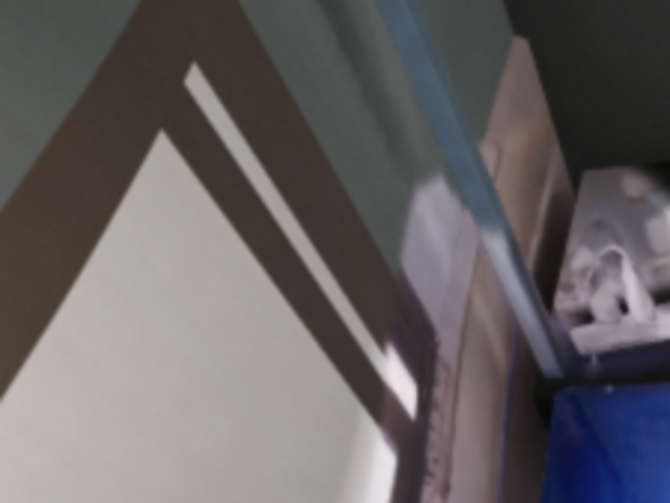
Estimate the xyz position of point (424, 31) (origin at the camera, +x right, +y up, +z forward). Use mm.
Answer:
(102, 230, 904)

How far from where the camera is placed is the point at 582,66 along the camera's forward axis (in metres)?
1.576

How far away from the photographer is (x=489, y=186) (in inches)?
39.76

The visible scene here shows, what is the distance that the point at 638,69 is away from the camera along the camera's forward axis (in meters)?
1.536

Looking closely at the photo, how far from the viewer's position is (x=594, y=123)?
165.3 centimetres

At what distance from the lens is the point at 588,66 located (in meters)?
1.571

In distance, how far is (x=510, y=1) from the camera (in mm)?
1538

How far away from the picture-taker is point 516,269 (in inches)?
41.88

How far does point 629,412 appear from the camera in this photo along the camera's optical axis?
1.031 meters

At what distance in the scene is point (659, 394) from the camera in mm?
1029
